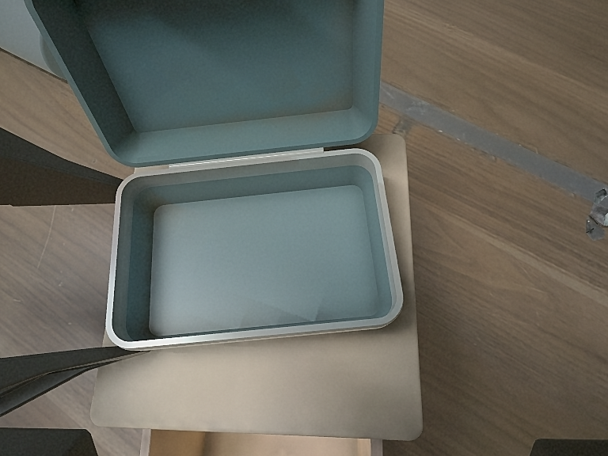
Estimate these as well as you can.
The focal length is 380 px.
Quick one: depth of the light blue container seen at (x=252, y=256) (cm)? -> 18.8
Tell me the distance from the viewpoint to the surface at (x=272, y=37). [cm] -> 15.5
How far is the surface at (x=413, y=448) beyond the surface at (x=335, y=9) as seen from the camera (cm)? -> 11.1
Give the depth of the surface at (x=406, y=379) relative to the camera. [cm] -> 16.9
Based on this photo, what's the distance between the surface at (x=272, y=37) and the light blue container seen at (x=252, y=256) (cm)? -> 9.8
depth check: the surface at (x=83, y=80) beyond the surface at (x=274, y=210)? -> no
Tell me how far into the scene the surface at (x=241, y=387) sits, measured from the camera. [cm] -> 17.2
